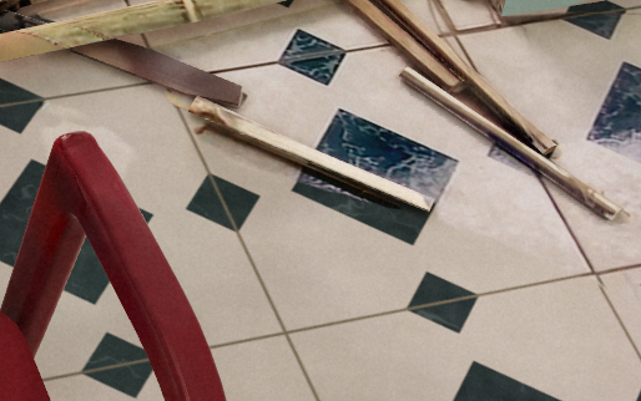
The distance between the camera and the point at (1, 364) comes out to 6.6 ft.
The real-world distance between the point at (377, 181) and the point at (246, 128) is approximately 0.4 ft.
Measured point to point, the dark flat strip located at (147, 59) and the long brown bamboo offcut located at (419, 56) are 0.9 ft apart.
The camera sees the thin bamboo offcut located at (601, 207) at a depth of 8.6 ft.
